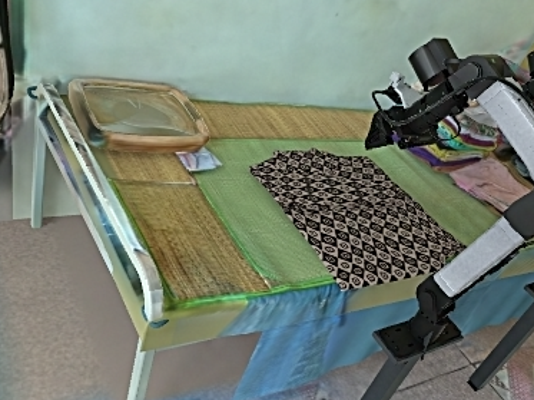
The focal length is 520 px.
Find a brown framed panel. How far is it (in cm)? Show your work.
Location: (133, 112)
Edge pixels: (73, 111), (204, 123)
Apparent size = sqrt((204 - 73)^2 + (123 - 111)^2) = 132 px
Actual size: about 34.7 cm
Distance from the camera = focal length * actual size / apparent size = 520 * 34.7 / 132 = 136.7 cm
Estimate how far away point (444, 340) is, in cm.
110.2
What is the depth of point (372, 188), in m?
1.57
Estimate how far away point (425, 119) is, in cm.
95.5
